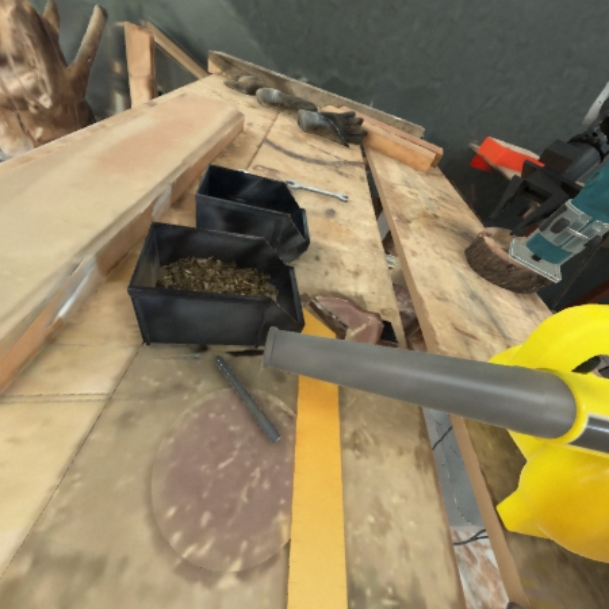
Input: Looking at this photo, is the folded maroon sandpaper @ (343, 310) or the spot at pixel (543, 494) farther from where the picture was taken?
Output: folded maroon sandpaper @ (343, 310)
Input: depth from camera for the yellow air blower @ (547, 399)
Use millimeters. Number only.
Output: 146
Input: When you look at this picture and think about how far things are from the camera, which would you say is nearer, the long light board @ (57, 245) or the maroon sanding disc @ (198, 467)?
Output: maroon sanding disc
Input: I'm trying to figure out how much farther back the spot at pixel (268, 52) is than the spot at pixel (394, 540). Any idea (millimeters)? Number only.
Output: 1120
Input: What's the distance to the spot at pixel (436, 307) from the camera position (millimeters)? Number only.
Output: 411
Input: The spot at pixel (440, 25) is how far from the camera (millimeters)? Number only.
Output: 1242
